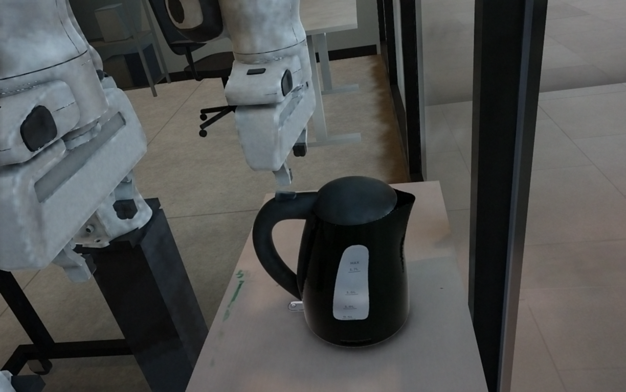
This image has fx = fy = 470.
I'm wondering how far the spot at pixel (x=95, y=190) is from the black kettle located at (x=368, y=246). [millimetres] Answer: 326 millimetres
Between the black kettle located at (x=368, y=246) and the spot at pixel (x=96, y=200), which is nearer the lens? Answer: The spot at pixel (x=96, y=200)
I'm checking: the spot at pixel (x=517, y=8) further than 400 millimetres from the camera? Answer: Yep
